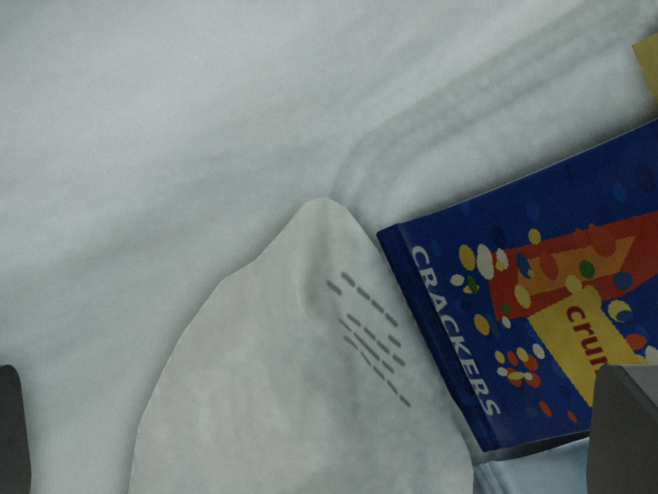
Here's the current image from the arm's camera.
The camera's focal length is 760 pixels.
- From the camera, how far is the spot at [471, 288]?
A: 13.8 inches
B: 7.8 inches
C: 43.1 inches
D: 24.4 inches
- B: 7.8 inches
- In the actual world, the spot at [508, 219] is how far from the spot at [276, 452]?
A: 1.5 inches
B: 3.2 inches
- B: 3.2 inches
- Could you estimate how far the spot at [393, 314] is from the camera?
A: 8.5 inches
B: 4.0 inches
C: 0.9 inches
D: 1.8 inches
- A: 8.5 inches
